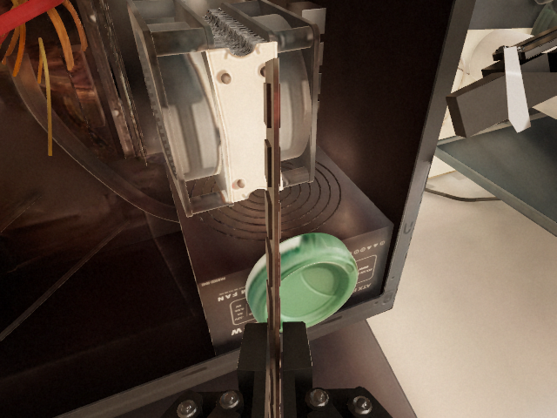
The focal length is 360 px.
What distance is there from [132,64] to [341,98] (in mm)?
163

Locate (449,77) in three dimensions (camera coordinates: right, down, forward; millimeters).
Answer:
(86, -67, 183)

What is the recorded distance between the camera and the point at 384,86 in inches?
9.30

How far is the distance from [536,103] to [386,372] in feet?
0.874

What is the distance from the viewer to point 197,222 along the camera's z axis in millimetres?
267

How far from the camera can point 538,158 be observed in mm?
410

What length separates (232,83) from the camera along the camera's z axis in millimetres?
175

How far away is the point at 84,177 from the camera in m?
0.320

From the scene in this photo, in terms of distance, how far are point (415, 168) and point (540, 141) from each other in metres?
0.331

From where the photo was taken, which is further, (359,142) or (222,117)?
(359,142)

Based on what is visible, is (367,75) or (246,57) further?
(367,75)

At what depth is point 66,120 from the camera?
0.288 m

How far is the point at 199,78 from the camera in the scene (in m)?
0.180

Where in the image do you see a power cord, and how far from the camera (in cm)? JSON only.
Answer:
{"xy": [465, 199], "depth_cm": 54.7}

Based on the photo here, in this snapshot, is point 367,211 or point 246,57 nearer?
point 246,57

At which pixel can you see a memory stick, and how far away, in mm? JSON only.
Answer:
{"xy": [275, 225], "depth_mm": 96}

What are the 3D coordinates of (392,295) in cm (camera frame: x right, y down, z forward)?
(9.4, 7.1, 29.8)

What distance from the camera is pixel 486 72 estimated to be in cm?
13.7

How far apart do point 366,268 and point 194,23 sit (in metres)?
0.204
